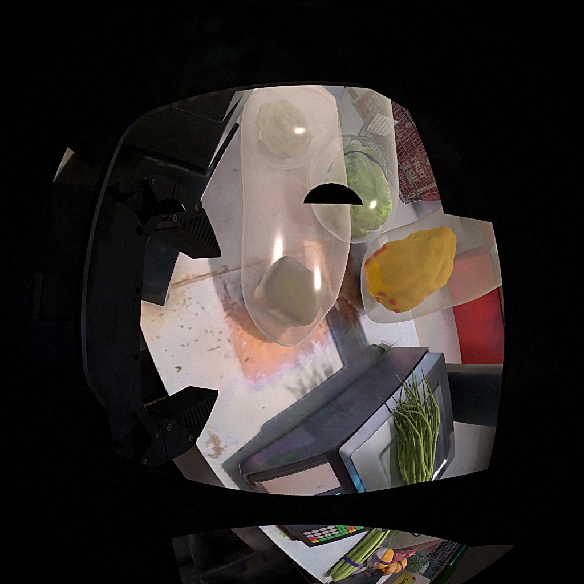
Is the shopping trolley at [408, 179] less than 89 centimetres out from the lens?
no
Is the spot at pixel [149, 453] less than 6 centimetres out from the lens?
no
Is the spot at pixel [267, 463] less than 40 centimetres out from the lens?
yes
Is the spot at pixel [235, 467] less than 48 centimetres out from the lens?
yes
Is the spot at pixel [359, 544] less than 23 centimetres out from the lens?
no
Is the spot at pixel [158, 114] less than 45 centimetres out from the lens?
yes
